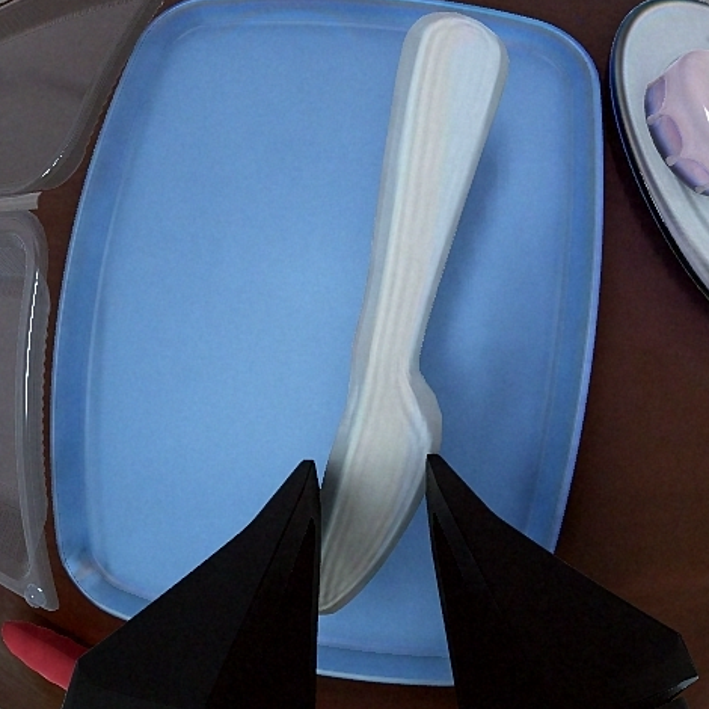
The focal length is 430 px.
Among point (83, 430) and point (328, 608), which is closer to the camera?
point (328, 608)

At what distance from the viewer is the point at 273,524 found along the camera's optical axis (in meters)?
0.072

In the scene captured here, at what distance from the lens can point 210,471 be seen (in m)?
0.167

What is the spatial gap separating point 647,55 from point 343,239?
181 mm

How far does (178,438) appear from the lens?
16.8 cm

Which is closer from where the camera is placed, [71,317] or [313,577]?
[313,577]

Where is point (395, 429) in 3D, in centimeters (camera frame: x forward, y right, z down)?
(10.3, 1.0, 1.8)

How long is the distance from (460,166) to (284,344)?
0.098m

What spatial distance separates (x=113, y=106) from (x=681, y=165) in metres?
0.258

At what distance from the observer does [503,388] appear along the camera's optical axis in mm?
158

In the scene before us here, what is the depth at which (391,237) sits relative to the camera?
0.094m

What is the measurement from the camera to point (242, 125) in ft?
0.534

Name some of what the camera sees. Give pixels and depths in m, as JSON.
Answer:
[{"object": "pink cupcake", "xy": [705, 106], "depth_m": 0.107}, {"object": "white knife", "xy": [438, 103], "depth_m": 0.087}]

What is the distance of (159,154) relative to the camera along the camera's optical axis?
166mm

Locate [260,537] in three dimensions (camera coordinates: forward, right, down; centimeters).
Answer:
(6.7, -1.6, 3.1)

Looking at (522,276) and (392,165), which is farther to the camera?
(522,276)

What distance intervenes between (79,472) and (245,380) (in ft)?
0.329

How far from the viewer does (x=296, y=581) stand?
88mm
